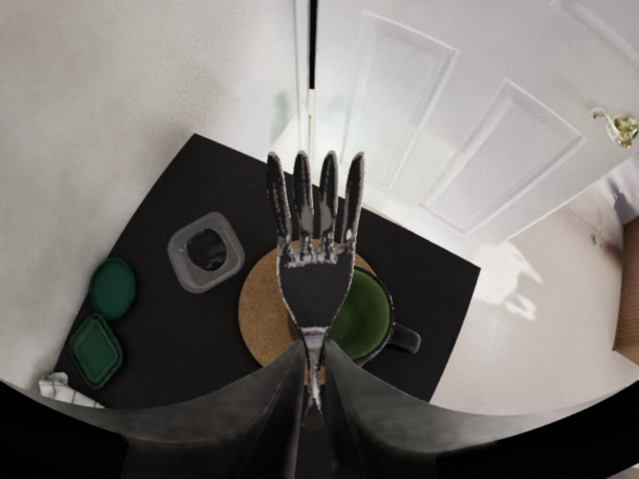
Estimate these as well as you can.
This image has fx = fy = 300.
Comparing how far the silver fork at (308, 288) and the surface at (183, 298) are from the camera, the nearer is the silver fork at (308, 288).
Comparing how far the green round plastic lid at (114, 273) and the surface at (282, 263) are from the camera, the nearer is the surface at (282, 263).
Comparing how far the green square tub lid at (104, 353) and the surface at (134, 467) are from the camera, the nearer is the surface at (134, 467).
